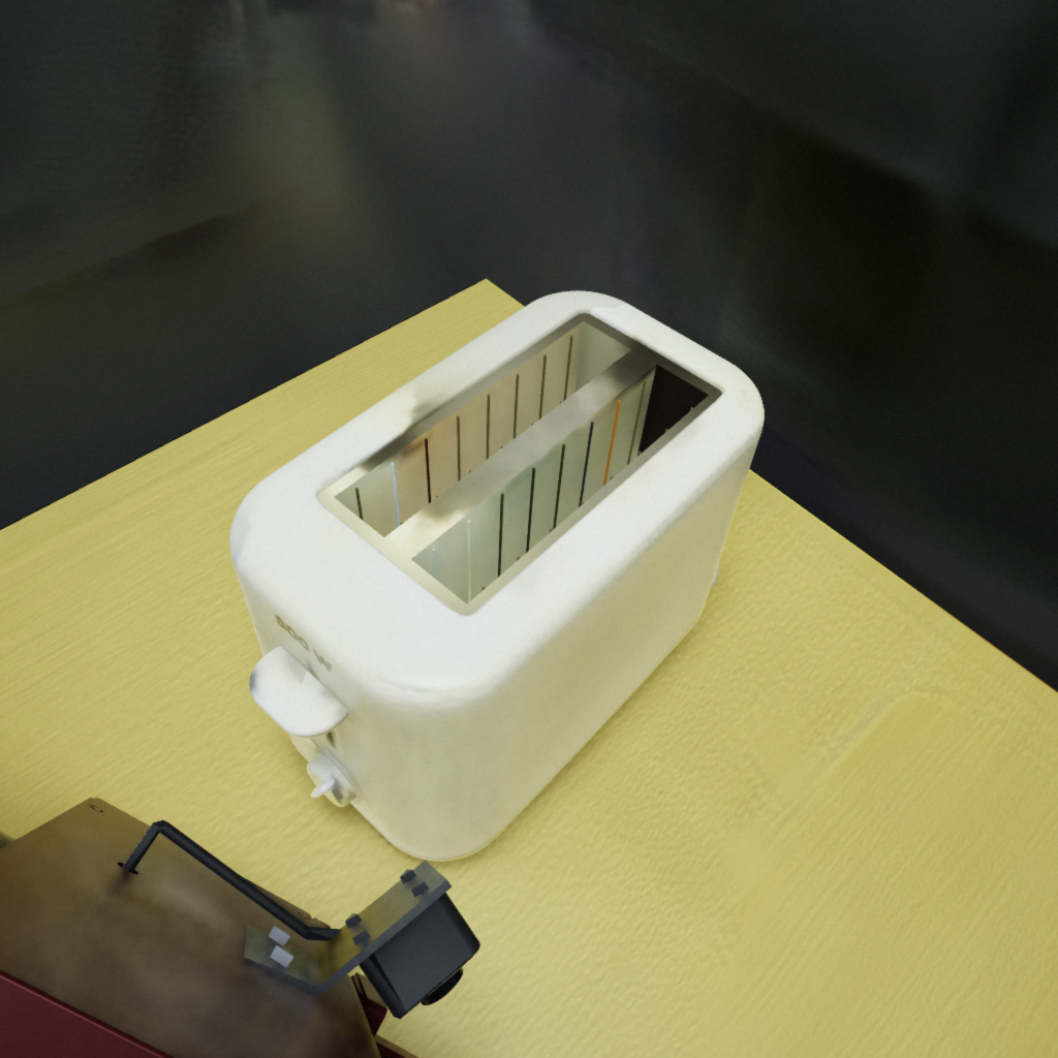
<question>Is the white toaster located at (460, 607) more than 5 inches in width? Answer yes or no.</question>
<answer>Yes</answer>
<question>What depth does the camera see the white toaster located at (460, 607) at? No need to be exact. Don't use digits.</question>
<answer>Twelve inches</answer>
